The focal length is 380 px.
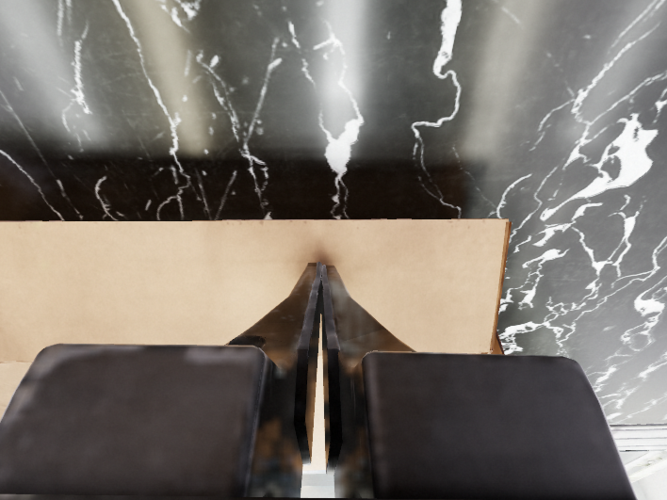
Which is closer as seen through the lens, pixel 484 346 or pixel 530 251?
pixel 484 346

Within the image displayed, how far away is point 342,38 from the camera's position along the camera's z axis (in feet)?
0.425

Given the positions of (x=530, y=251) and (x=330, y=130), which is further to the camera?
(x=530, y=251)

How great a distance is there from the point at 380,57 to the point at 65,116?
0.402 feet

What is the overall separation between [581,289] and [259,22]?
236 millimetres

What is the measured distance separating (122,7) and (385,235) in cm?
11.7

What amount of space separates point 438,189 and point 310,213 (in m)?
0.062

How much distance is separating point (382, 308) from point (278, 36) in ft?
0.357

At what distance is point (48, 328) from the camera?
155 mm

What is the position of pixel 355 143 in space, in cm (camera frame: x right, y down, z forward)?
(0.9, -4.5, 16.0)

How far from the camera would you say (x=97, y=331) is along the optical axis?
0.513 feet

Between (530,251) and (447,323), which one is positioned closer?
(447,323)

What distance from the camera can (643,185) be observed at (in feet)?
0.590

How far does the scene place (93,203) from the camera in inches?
7.10

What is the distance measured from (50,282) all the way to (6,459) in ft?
0.476

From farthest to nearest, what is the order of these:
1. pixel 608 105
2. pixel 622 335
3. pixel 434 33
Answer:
pixel 622 335 > pixel 608 105 > pixel 434 33

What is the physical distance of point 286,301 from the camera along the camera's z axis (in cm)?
10.2

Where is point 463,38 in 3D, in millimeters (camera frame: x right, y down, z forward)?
(45, -73, 130)

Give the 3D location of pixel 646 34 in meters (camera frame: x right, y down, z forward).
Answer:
(0.108, -0.074, 0.131)

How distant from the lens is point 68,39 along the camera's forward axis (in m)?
0.128

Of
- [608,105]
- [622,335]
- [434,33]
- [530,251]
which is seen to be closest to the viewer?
[434,33]

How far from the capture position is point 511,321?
26.6cm

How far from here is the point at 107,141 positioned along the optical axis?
0.513 ft
